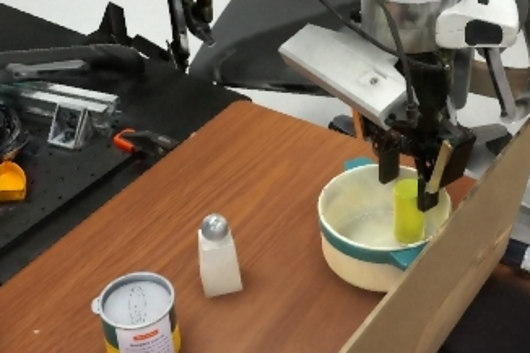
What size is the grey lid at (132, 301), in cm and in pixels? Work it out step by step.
Physical size ≈ 6.7 cm
Edge pixels: (97, 313), (173, 288)
Apparent size = √((173 - 97)² + (313 - 288)²) = 80 px
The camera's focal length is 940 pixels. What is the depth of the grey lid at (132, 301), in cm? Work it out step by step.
Depth = focal length × physical size / apparent size = 940 × 6.7 / 80 = 78.7 cm
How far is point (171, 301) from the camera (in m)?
0.801
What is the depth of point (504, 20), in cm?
76.7
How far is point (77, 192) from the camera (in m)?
1.087
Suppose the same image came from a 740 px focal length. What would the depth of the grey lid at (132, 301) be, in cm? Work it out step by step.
Depth = focal length × physical size / apparent size = 740 × 6.7 / 80 = 62.0 cm
